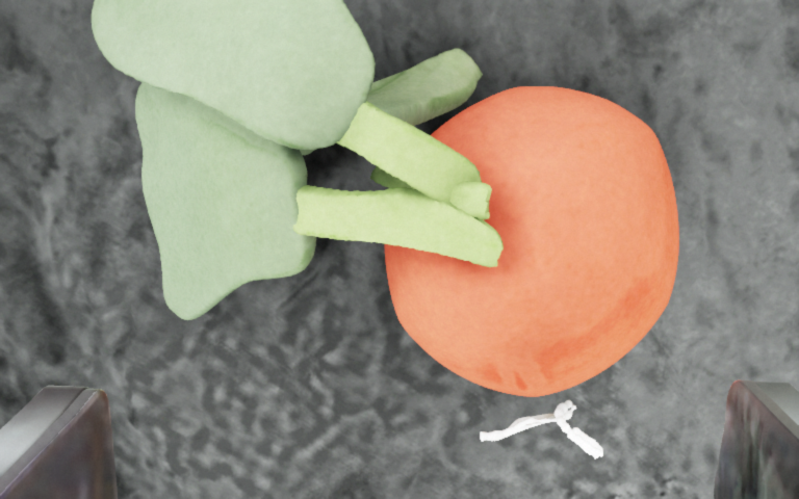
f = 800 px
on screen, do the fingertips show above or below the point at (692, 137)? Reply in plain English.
The fingertips appear below the point at (692, 137) in the shot.
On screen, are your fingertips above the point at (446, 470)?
Yes.
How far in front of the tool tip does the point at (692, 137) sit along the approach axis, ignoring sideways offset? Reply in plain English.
Along the tool axis, the point at (692, 137) sits beyond the tool tip by 12.7 cm.
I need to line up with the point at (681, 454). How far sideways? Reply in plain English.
The left/right gap between the gripper fingers and the point at (681, 454) measures 9.3 cm right.
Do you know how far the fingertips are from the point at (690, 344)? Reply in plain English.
From the end effector fingertips to the point at (690, 344) it is 16.3 cm.
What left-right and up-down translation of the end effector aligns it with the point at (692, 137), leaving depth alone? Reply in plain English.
Before approaching the point at (692, 137), the arm must first move 8.6 cm right and 2.4 cm up.
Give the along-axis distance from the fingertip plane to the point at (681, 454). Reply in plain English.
The approach-axis offset between the TCP and the point at (681, 454) is 12.7 cm.
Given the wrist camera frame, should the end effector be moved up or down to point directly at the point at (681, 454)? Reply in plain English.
The gripper, to aim squarely at the point at (681, 454), must move in the image down.
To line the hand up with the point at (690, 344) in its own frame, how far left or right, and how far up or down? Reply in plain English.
The sideways and vertical offset from the gripper's axis to the point at (690, 344) is 9.2 cm right and 4.3 cm down.
